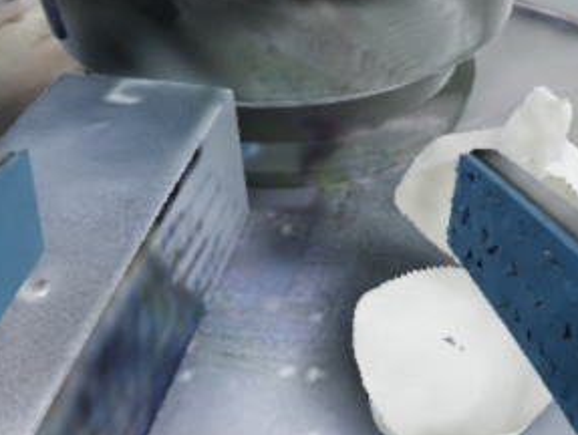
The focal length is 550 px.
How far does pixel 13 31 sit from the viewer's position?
1.388ft

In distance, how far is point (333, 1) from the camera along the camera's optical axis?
18.9cm

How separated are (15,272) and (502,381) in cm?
18.8

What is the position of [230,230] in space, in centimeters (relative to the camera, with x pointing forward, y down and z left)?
(24.5, 0.6, 2.6)

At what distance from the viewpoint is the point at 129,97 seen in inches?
8.44

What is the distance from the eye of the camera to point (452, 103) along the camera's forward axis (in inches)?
11.84

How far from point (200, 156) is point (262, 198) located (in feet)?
0.286

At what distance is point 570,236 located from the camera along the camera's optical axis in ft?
0.211

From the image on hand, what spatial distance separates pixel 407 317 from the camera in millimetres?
224

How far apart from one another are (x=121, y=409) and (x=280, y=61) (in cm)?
14.0

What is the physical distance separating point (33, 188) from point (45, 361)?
0.066 meters

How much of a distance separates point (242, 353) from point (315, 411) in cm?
3.9

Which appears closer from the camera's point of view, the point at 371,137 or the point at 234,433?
the point at 234,433

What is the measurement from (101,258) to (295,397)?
0.095m

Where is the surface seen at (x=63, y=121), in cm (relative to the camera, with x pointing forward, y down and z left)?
(20.6, -3.8, 9.0)

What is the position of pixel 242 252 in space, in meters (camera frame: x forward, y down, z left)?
(0.256, 0.016, 0.021)

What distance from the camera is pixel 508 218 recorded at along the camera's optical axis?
0.252ft

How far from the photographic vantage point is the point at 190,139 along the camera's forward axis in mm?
194

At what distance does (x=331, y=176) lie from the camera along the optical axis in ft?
0.906
